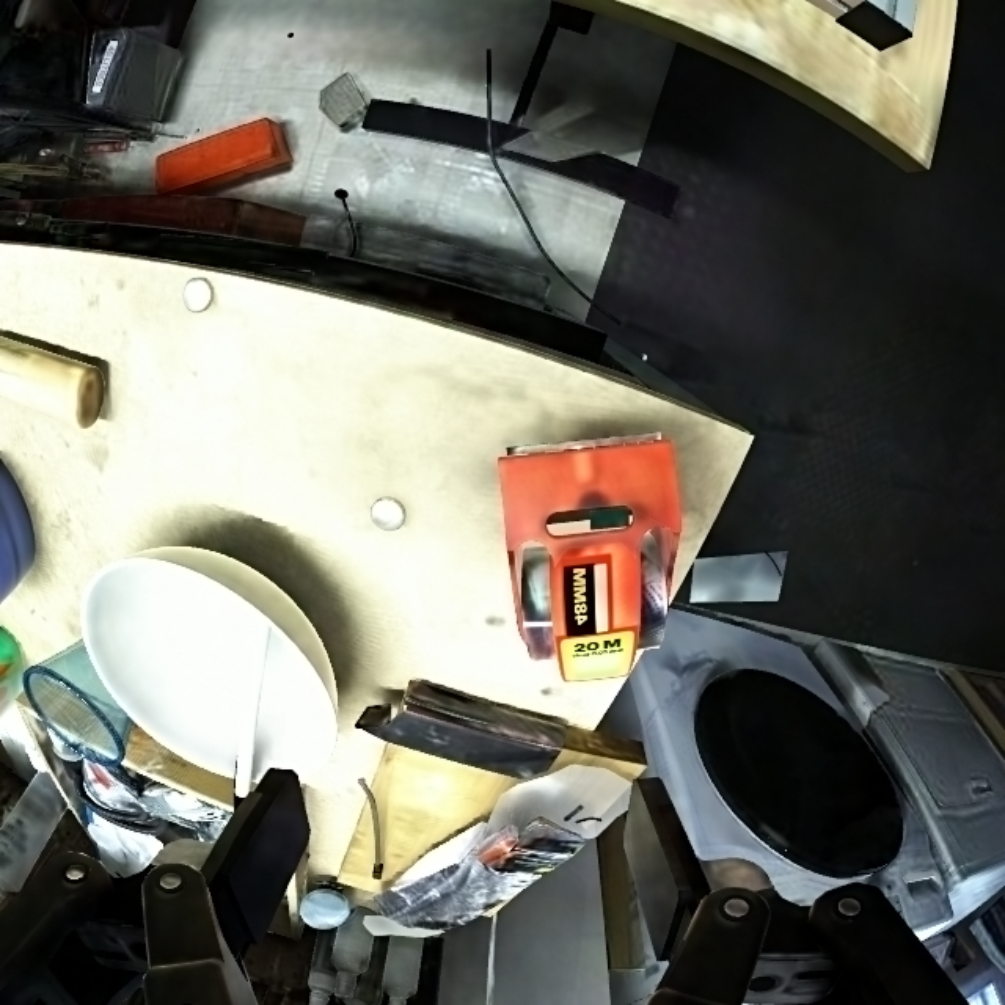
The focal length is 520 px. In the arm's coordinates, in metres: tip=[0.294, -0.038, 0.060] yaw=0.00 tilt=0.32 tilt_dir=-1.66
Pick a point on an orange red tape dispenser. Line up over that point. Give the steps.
Orange red tape dispenser: pixel (613, 603)
Spot straight below the gripper: (489, 543)
Gap right in the image ≈ 0.043 m
Gap up in the image ≈ 0.012 m (measured in the arm's xy plane; from this camera angle, the point appears below the landing spot)
Image right, in the arm's axes = (cos(yaw), sin(yaw)) = (cos(0.00), sin(0.00)) = (1.000, 0.000)
Image up, in the arm's axes = (-sin(yaw), cos(yaw)) = (0.000, 1.000)
Move = gap right × image right + gap up × image up = 0.043 × (1.000, 0.000) + 0.012 × (0.000, 1.000) = (0.043, 0.012) m
New position = tip + move = (0.294, -0.038) + (0.043, 0.012) = (0.337, -0.026) m
Length of the move = √(0.043² + 0.012²) = 0.045 m
Lined up already (within 0.02 m)? 0.045 ≥ 0.02, so no
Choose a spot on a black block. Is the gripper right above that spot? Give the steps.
Black block: pixel (533, 748)
Spot straight below the gripper: (489, 543)
Gap right in the image ≈ 0.022 m
Gap up in the image ≈ -0.108 m
Image right, in the arm's axes = (cos(yaw), sin(yaw)) = (cos(0.00), sin(0.00)) = (1.000, 0.000)
Image up, in the arm's axes = (-sin(yaw), cos(yaw)) = (0.000, 1.000)
Move = gap right × image right + gap up × image up = 0.022 × (1.000, 0.000) + (-0.108) × (0.000, 1.000) = (0.022, -0.108) m
New position = tip + move = (0.294, -0.038) + (0.022, -0.108) = (0.316, -0.146) m
Length of the move = √(0.022² + (-0.108)²) = 0.110 m
Lined up (within 0.02 m)? 0.110 ≥ 0.02, so no
